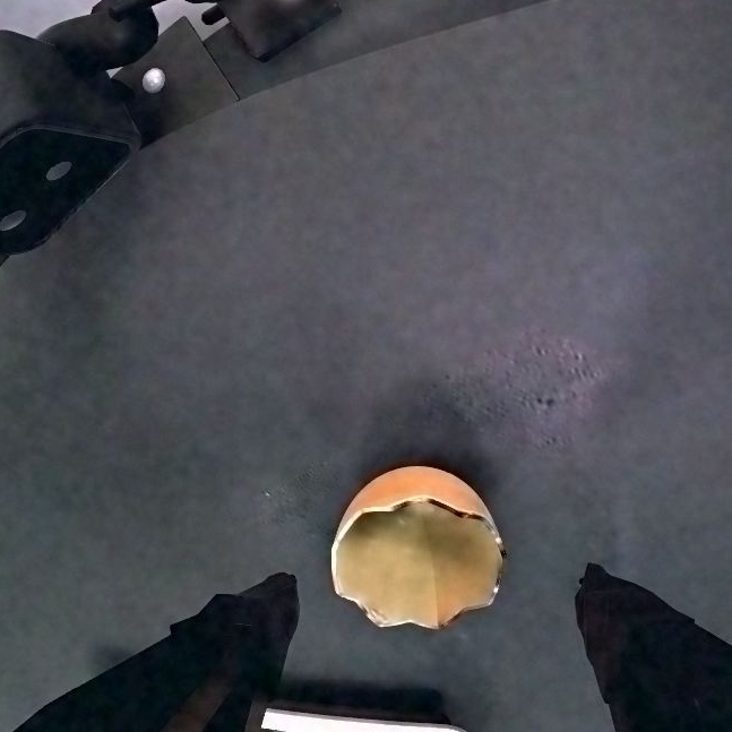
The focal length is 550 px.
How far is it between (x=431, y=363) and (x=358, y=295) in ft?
0.083

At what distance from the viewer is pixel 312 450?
150 mm

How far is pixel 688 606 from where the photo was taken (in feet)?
0.541

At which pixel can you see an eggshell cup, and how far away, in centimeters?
(433, 525), 15.1 centimeters

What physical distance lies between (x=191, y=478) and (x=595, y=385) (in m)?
0.119

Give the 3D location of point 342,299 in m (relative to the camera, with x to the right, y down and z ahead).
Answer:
(-0.006, -0.016, 0.133)

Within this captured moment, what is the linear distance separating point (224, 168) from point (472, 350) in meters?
0.076

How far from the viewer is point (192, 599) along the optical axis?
0.588 ft

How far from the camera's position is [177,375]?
0.145 metres

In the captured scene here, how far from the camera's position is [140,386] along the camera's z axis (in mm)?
147

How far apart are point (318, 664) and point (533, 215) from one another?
17.4cm

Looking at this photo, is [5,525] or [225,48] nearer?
[225,48]

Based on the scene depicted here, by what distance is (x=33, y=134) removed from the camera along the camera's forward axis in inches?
3.22

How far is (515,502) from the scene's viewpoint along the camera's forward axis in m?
0.151

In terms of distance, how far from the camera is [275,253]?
0.130 metres

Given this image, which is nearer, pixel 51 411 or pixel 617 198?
pixel 617 198

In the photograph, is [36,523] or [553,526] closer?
[553,526]

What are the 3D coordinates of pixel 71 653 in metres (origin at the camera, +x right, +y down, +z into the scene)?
(-0.142, 0.130, 0.206)
